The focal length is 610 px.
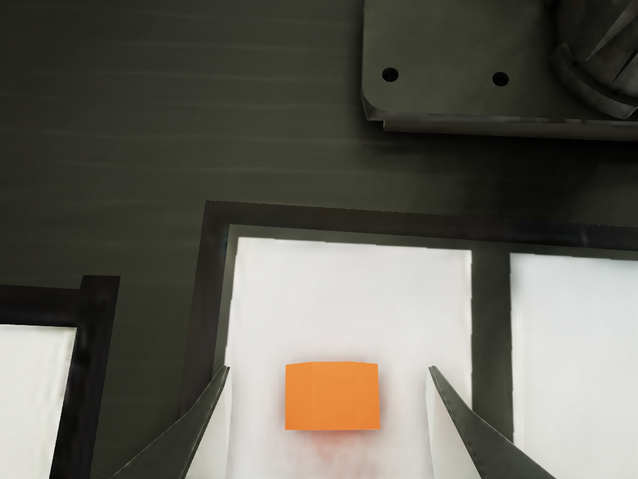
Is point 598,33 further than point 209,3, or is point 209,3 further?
point 209,3

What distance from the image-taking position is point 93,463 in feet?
0.670

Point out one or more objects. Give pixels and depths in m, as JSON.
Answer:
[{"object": "orange block", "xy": [310, 395], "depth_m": 0.182}]

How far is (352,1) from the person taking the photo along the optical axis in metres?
0.257

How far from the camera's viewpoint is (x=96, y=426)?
0.207 m

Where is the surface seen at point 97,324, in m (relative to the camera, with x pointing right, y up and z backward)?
(-0.079, -0.030, -0.218)

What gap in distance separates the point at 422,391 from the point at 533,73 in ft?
0.396

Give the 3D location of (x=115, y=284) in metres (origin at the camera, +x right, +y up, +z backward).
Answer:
(-0.074, -0.016, -0.222)

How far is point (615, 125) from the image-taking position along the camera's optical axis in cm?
22.6

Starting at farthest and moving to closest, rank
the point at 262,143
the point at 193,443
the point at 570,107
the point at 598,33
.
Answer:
1. the point at 262,143
2. the point at 570,107
3. the point at 598,33
4. the point at 193,443

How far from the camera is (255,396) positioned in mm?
210

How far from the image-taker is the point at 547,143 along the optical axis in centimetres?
23.8

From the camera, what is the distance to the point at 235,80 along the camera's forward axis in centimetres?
24.6

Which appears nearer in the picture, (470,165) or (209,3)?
(470,165)

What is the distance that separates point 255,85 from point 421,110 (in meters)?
0.070

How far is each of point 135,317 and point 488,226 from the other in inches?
5.27

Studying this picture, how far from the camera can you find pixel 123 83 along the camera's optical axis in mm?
246
